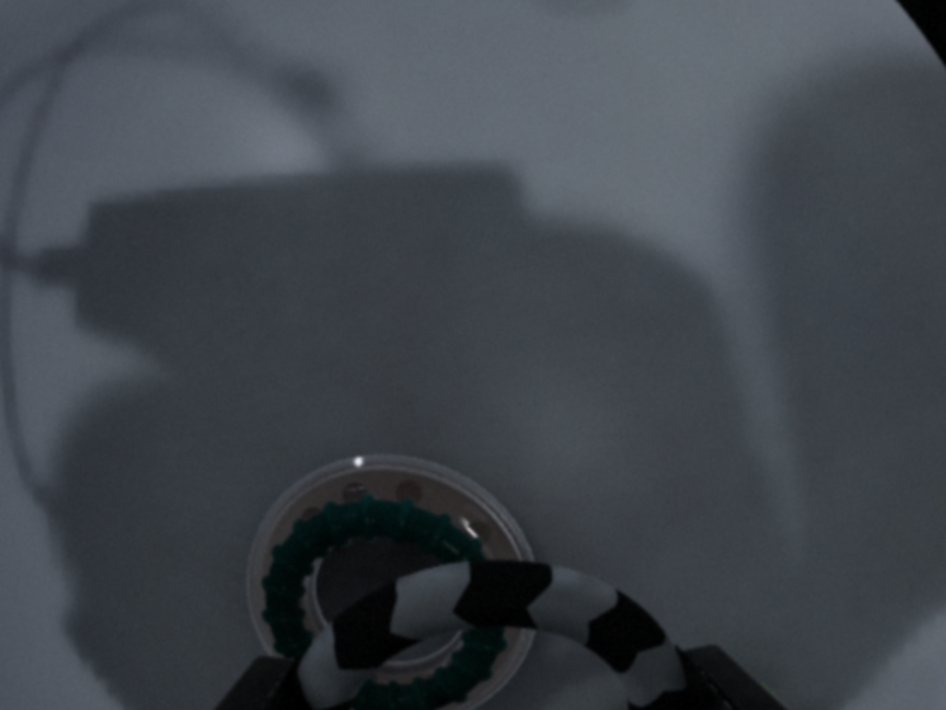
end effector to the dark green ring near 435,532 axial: 0.04 m
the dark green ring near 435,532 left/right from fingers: 0.01 m left
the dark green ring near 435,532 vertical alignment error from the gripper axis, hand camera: 0.02 m up
